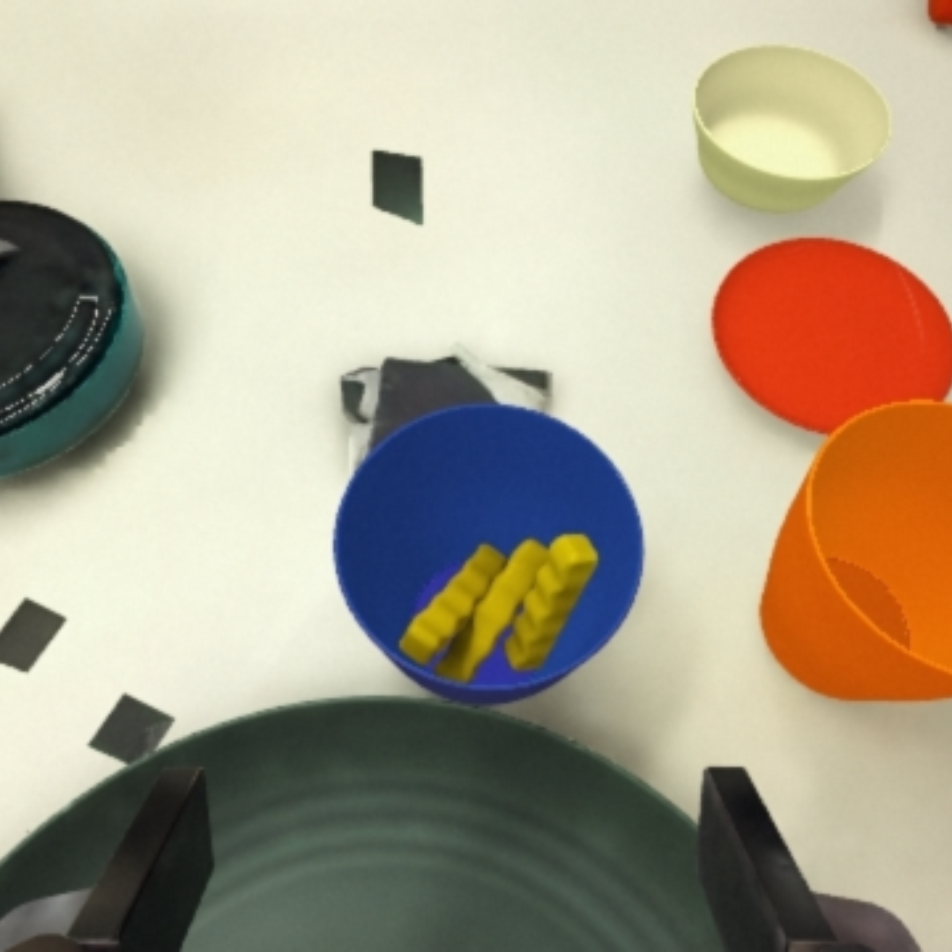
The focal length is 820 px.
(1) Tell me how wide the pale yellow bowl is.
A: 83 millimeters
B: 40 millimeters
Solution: A
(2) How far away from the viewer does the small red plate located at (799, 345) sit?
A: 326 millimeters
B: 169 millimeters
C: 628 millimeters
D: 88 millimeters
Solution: A
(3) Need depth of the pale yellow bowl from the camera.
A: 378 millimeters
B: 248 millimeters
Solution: A
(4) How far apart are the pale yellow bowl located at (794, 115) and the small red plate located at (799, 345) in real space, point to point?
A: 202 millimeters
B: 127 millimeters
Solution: B
